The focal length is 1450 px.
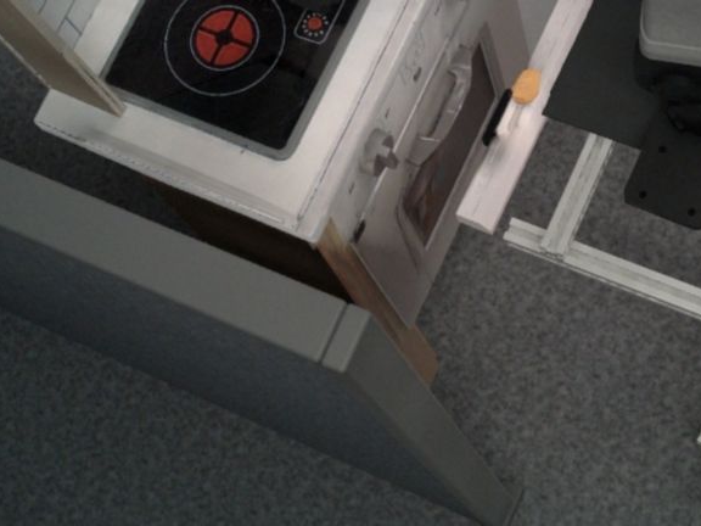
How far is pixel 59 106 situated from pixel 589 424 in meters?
0.785

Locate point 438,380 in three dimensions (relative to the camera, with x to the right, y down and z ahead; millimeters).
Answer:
(109, 145, 1793)

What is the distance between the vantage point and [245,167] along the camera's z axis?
122.2cm

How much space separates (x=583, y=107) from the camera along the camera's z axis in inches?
45.96

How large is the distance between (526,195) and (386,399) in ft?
2.822

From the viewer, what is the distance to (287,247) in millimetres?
1510

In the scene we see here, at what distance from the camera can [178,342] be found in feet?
4.056

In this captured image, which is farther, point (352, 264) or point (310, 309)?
point (352, 264)

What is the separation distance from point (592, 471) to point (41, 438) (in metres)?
0.704

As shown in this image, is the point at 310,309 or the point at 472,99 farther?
the point at 472,99

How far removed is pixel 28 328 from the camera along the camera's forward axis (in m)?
1.931

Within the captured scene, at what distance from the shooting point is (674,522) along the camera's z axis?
168.4cm

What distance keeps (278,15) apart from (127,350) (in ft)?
1.660

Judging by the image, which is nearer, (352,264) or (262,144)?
(262,144)

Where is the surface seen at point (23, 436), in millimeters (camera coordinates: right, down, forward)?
(-422, 224, 1887)

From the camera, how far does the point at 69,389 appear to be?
6.211 feet

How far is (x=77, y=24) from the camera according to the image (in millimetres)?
1282
